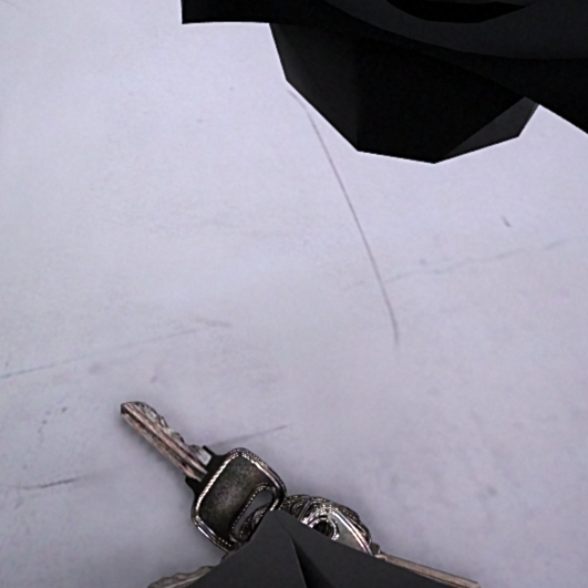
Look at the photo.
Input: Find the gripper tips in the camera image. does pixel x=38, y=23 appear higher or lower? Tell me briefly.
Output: Pixel x=38, y=23 is higher in the camera image.
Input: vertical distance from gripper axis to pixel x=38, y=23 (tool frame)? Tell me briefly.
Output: You need 18.1 centimeters up.
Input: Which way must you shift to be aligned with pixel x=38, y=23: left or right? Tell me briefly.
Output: Left, judging by the image.
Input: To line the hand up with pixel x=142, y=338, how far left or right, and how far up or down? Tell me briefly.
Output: The move is 4.0 centimeters left and 4.4 centimeters up.
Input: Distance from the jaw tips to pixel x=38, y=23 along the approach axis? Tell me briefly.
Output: 9.9 centimeters ahead.
